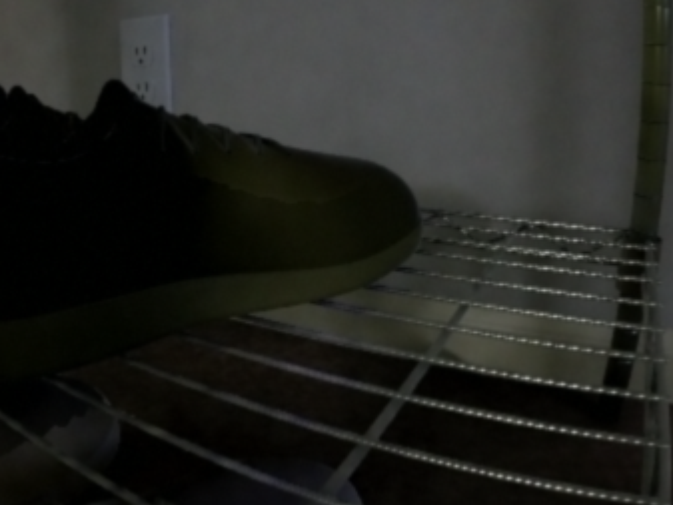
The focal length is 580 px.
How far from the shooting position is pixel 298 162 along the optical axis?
0.285 metres

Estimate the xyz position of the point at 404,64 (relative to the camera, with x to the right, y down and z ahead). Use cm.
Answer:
(5.7, -15.3, 45.6)

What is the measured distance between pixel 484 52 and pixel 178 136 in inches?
10.78

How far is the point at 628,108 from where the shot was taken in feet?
1.273

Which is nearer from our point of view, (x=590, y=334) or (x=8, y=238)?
(x=8, y=238)

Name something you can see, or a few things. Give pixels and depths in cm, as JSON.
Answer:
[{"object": "olive shoe", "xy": [160, 182], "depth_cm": 23.7}, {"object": "shoe rack", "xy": [618, 372], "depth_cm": 39.7}]

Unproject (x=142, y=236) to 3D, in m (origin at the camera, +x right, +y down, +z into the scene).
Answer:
(-0.079, -0.006, 0.229)

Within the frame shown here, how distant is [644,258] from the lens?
35.9cm

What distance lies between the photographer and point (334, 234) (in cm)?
27.7

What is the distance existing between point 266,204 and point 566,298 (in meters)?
0.302

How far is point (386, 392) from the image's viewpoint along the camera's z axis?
0.208m

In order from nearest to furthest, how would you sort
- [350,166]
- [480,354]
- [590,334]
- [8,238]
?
[8,238] < [350,166] < [590,334] < [480,354]

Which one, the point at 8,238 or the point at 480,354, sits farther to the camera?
the point at 480,354

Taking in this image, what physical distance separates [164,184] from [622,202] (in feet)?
1.122

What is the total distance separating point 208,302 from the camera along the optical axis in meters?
0.253

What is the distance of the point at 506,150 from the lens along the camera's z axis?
0.441m

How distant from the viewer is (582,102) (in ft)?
1.321

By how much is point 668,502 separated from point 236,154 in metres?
0.226
